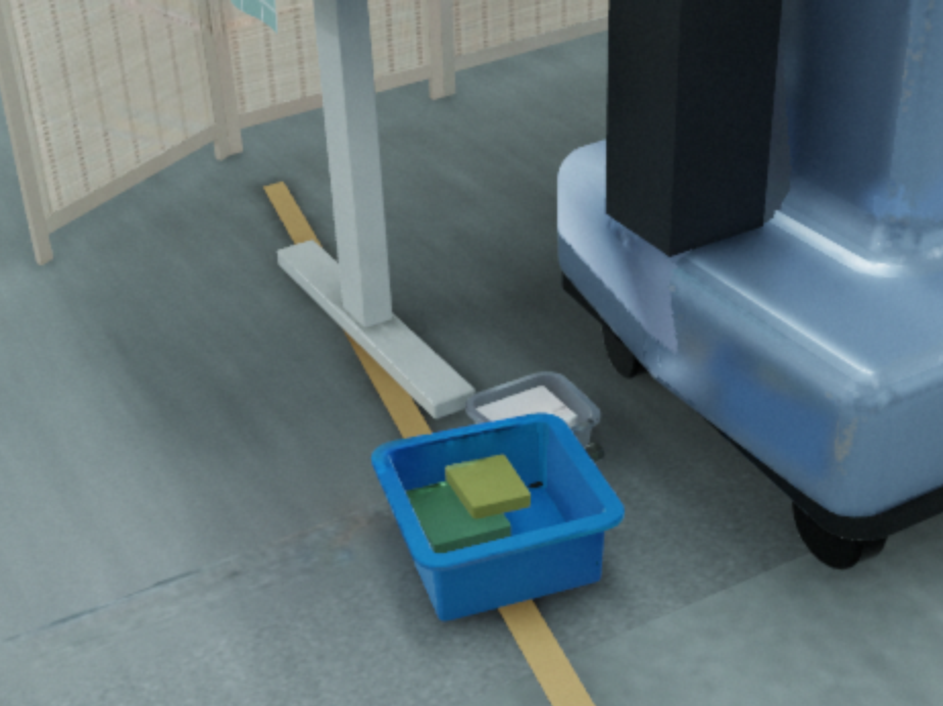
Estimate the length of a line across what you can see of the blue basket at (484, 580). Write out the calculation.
True size ≈ 26.5 cm
Opposite edges: (402, 535), (608, 481)
Apparent size = sqrt((608 - 402)^2 + (535 - 481)^2) = 213 px
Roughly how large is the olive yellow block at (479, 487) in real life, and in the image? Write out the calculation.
True size ≈ 8.4 cm
Opposite edges: (456, 493), (520, 479)
Apparent size = sqrt((520 - 456)^2 + (493 - 479)^2) = 66 px
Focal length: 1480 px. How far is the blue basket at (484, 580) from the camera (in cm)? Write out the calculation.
Depth = focal length * true size / apparent size = 1480 * 26.5 / 213 = 184.1 cm
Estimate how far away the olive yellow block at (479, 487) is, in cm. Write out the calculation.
Depth = focal length * true size / apparent size = 1480 * 8.4 / 66 = 188.4 cm
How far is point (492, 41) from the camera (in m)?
3.09
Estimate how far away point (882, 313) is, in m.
1.66
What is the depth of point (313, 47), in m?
2.92
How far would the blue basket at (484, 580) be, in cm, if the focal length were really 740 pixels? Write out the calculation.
Depth = focal length * true size / apparent size = 740 * 26.5 / 213 = 92.1 cm
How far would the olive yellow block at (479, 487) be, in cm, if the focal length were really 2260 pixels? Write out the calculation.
Depth = focal length * true size / apparent size = 2260 * 8.4 / 66 = 287.6 cm
